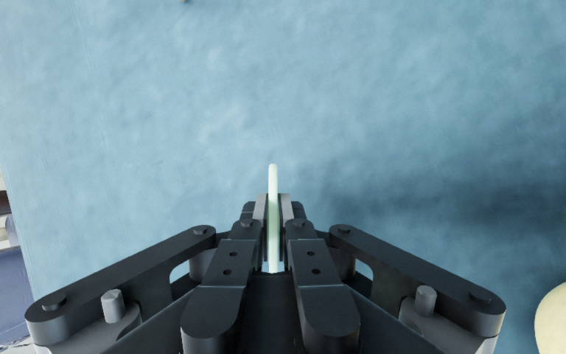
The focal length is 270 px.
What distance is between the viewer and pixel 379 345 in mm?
62

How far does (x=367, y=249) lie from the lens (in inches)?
3.86

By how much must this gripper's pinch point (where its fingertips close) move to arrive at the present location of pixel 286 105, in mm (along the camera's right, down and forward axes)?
(8, -73, 46)

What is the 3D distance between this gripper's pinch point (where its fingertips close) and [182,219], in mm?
117

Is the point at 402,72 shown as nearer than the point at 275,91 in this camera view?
Yes

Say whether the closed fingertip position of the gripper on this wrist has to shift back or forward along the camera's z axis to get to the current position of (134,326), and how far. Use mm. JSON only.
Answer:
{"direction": "back", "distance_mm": 78}

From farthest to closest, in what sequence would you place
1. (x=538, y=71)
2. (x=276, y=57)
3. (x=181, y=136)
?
(x=181, y=136) > (x=276, y=57) > (x=538, y=71)

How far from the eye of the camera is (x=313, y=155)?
0.197 meters

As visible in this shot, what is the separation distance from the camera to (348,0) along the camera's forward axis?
18.3cm

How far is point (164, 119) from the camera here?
0.238 meters

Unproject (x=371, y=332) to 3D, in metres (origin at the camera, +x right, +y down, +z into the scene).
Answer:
(0.021, 0.037, 0.065)

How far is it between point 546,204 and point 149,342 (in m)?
0.202

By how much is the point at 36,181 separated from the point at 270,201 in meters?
0.302

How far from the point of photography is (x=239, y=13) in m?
0.209

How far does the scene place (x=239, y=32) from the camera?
0.210m

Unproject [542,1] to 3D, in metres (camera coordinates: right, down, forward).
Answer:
(0.142, -0.096, 0.150)

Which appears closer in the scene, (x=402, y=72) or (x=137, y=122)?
(x=402, y=72)

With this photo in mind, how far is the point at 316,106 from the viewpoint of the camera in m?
0.194

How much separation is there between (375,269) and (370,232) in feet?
0.318

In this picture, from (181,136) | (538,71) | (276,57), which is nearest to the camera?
(538,71)

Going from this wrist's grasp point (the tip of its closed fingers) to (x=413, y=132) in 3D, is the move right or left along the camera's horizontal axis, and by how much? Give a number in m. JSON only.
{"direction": "right", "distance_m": 0.088}

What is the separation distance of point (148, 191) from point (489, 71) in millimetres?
268

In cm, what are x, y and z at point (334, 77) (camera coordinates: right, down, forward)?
(3.5, -6.9, 18.9)

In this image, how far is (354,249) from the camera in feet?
0.330

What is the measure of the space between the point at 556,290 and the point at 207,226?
0.176 metres

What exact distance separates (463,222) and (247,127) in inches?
6.25
